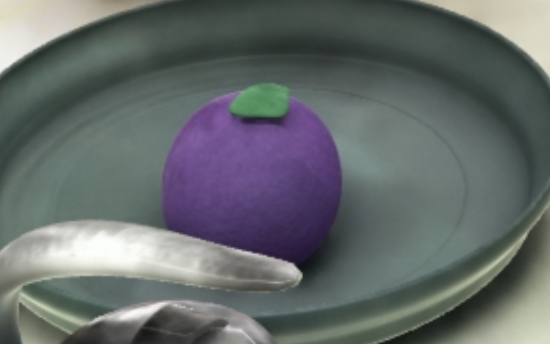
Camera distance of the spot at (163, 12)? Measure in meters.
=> 0.715
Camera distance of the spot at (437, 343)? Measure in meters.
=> 0.552
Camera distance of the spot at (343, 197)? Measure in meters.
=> 0.624
